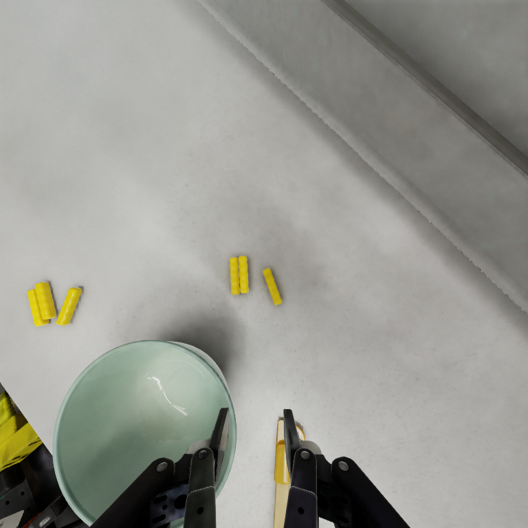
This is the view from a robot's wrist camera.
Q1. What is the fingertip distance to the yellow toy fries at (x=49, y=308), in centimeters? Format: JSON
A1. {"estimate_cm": 32.1}

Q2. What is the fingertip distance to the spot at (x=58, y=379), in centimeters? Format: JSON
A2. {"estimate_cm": 30.3}

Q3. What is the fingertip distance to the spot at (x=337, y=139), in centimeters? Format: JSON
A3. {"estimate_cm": 37.3}

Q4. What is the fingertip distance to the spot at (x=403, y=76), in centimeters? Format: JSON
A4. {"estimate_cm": 36.0}

